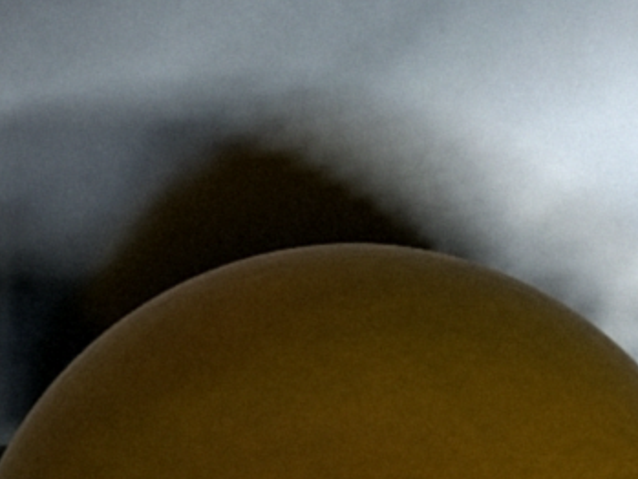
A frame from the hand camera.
Who is nearer to the camera, point (523, 408) or point (324, 0)?

Point (523, 408).

At what distance from the camera does point (415, 202) appear?

199 mm.

Give me the range from the camera to point (470, 295).

167 mm.

